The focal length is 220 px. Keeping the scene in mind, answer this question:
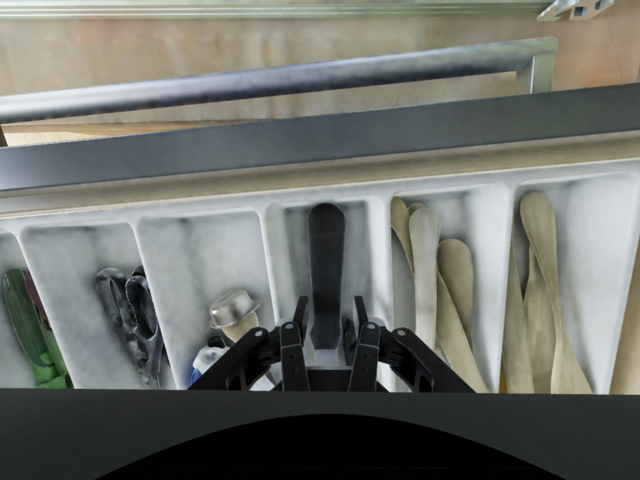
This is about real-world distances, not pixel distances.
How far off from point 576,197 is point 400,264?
0.165m

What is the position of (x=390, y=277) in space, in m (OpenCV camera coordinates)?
(0.058, 0.029, 0.174)

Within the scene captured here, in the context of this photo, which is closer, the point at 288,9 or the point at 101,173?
the point at 101,173

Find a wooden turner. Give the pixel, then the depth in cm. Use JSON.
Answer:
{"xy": [567, 366], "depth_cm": 18.4}

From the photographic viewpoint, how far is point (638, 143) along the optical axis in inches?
4.29

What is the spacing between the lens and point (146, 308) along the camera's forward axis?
0.737 ft

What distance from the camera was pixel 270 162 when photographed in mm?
101

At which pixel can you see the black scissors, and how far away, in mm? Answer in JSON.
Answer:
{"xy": [128, 327], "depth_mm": 231}

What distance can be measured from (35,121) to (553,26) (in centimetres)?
39.2

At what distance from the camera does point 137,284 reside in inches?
8.65

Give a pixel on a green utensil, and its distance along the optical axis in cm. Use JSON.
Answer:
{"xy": [35, 349], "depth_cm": 24.8}

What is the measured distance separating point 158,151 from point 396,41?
0.173 metres

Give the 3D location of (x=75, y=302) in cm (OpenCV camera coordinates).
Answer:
(-21.7, 5.6, 21.5)

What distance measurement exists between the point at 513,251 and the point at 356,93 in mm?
191

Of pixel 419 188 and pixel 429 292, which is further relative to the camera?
pixel 429 292

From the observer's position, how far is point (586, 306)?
0.187m

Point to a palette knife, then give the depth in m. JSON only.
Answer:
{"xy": [327, 236], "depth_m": 0.194}

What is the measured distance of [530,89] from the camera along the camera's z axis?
111mm

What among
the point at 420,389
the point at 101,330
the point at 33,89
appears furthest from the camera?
the point at 101,330

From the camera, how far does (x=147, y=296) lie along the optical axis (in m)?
0.221

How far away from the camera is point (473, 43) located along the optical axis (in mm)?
154
